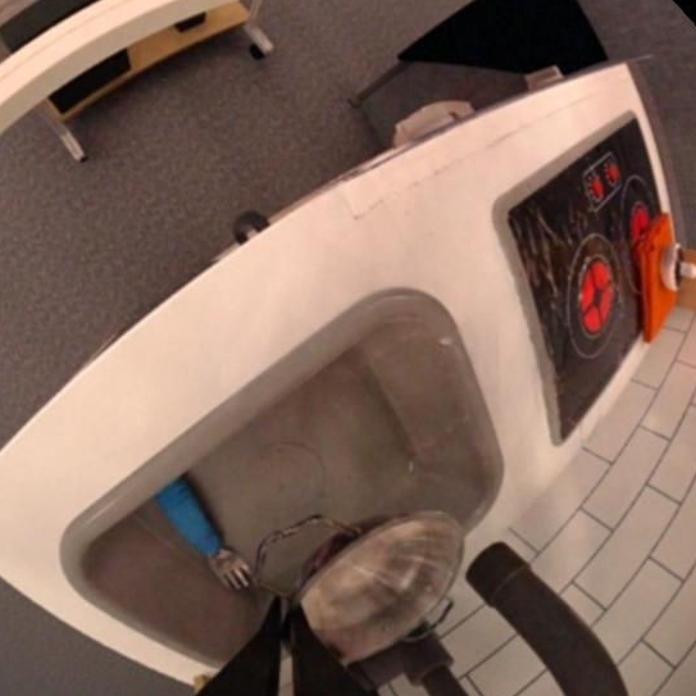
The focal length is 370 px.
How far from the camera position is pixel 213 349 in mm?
135

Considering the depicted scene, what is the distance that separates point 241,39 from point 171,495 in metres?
0.914

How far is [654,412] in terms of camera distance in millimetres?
259

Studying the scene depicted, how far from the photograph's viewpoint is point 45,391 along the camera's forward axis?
0.600 m

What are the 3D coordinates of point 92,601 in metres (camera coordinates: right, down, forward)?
(-0.129, 0.133, 0.125)

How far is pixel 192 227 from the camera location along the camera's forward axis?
0.678 metres

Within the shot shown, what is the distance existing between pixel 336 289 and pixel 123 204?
685mm

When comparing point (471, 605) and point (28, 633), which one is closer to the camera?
point (471, 605)

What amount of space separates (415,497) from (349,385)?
10.6 centimetres

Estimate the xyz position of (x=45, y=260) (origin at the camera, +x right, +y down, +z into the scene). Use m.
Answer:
(-0.603, -0.194, 0.553)

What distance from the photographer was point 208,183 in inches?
26.38

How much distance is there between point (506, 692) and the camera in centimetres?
14.8

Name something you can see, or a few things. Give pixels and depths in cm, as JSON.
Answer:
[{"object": "orange folded cloth", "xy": [656, 295], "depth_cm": 27.3}, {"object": "silver metal pan", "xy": [381, 596], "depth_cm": 17.0}, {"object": "fork", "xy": [189, 508], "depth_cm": 19.4}]

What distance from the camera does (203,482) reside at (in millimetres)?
210

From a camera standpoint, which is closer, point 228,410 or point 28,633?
point 228,410

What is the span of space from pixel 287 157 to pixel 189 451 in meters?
0.752

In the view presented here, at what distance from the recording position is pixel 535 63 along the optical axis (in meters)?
0.374

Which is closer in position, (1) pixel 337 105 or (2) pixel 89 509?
(2) pixel 89 509
